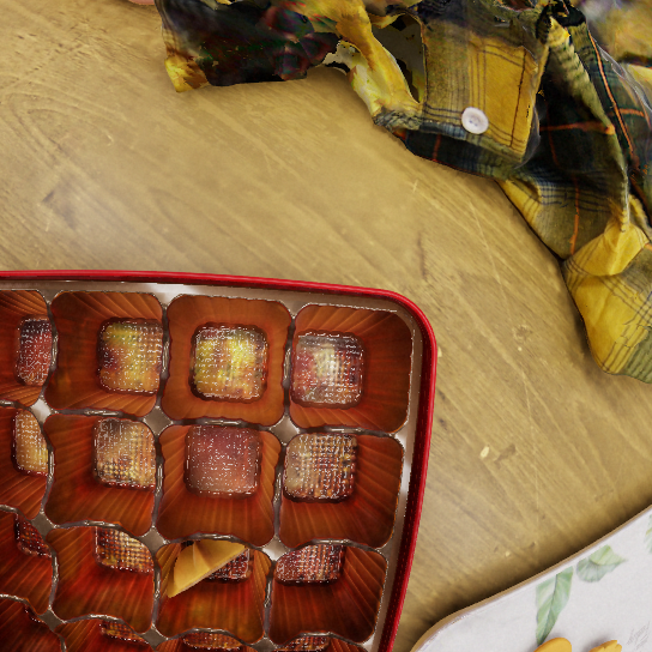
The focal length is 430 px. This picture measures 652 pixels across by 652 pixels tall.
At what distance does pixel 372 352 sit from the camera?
0.612ft

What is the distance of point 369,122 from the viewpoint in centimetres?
21.6

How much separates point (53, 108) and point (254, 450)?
21.2 cm

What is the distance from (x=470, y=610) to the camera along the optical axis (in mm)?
182

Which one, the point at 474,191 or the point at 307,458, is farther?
the point at 474,191

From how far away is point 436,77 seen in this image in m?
0.175

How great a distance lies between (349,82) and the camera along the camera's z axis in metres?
0.216

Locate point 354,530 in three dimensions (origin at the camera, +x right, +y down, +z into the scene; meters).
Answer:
(0.013, 0.079, 0.157)

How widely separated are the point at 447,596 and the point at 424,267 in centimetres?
17.5

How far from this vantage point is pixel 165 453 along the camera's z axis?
142 millimetres

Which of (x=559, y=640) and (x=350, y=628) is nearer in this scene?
(x=350, y=628)

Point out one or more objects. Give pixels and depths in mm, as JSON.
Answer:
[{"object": "brown compartment container", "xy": [49, 609], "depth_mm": 115}]

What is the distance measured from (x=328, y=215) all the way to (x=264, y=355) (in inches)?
2.96

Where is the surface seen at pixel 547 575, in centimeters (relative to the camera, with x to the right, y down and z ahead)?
(12.9, 13.0, 19.1)

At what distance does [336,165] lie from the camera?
0.210 metres

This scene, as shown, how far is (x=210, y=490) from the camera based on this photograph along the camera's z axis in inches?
6.92

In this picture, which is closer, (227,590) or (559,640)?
(227,590)

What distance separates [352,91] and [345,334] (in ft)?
0.444
